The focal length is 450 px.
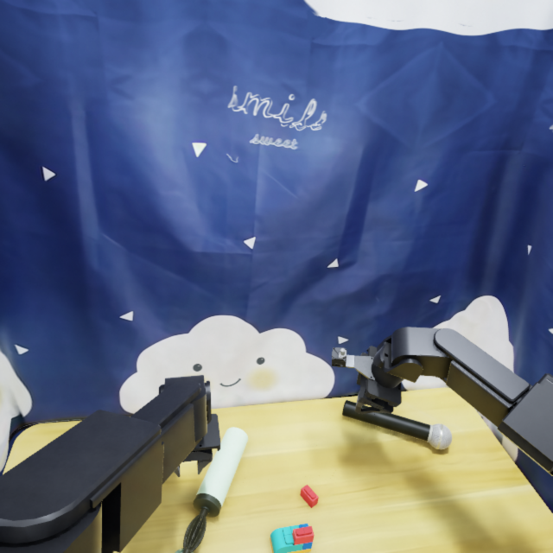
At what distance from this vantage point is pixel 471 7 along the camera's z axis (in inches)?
26.35

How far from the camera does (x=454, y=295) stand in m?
0.99

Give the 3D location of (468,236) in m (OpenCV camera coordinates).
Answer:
(0.391, -0.082, 0.913)

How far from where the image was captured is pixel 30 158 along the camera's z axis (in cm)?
67.6

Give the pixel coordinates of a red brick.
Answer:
[307,535]

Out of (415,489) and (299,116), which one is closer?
(299,116)

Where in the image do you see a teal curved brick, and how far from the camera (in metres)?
(277, 539), 0.732 metres

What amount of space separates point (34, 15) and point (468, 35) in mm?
619

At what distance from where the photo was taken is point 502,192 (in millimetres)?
884

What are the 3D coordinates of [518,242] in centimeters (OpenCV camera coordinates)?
(48.9, -6.9, 90.9)

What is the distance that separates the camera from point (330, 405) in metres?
1.03

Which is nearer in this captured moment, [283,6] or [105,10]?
[105,10]

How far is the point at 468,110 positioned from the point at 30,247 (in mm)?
780

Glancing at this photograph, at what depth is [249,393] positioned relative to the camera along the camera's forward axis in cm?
99.4

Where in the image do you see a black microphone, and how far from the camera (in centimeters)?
[399, 424], 95.2 centimeters

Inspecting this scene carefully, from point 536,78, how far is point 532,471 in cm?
73.7

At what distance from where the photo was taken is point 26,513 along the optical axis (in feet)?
1.09

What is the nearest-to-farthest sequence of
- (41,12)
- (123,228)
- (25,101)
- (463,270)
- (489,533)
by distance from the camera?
(41,12) → (25,101) → (123,228) → (489,533) → (463,270)

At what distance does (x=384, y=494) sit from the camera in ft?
2.78

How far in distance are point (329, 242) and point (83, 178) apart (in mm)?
421
